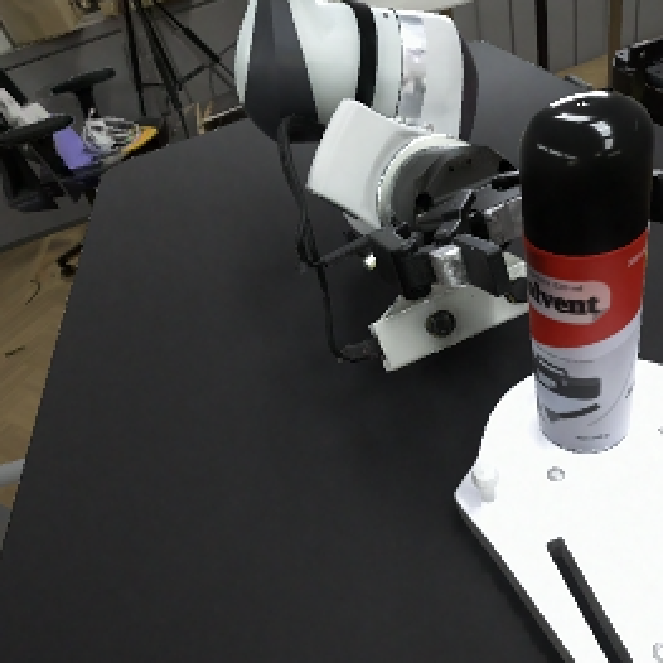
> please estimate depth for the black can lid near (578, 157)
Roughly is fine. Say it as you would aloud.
Twenty-one centimetres
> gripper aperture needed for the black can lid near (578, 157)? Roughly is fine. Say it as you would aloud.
Five centimetres
